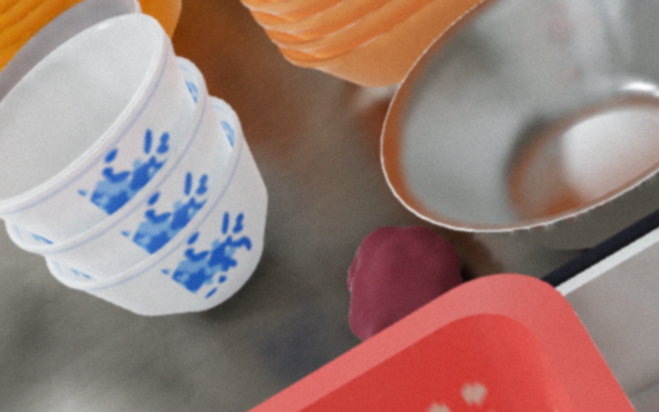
The depth at the rice bowls at (83, 129) is 489 millimeters.
The depth at the steel bowl at (583, 63) is 428 millimeters.
The depth at the spot at pixel (313, 262) is 464 millimeters.
The depth at the spot at pixel (39, 346) is 543 millimeters.
The depth at the spot at pixel (510, 85) is 433 millimeters.
